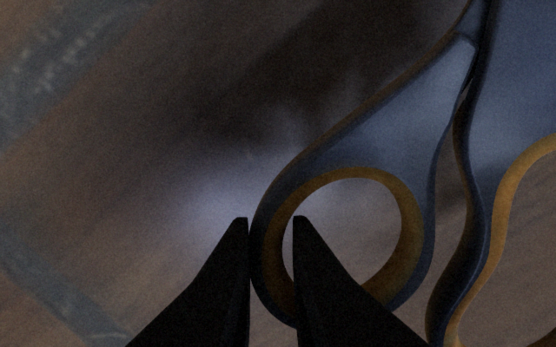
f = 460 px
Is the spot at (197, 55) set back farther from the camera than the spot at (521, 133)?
Yep
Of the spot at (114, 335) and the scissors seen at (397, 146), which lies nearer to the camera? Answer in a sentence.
In the depth comparison of the spot at (114, 335) and the scissors seen at (397, 146), the closer one is the scissors seen at (397, 146).
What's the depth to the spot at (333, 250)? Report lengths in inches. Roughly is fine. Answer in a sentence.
Relative to the camera, the spot at (333, 250) sits at a depth of 7 inches.
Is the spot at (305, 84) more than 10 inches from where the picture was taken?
Nope
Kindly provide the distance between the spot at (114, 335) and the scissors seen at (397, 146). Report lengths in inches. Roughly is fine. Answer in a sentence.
The estimated distance from the scissors seen at (397, 146) to the spot at (114, 335) is 6 inches.
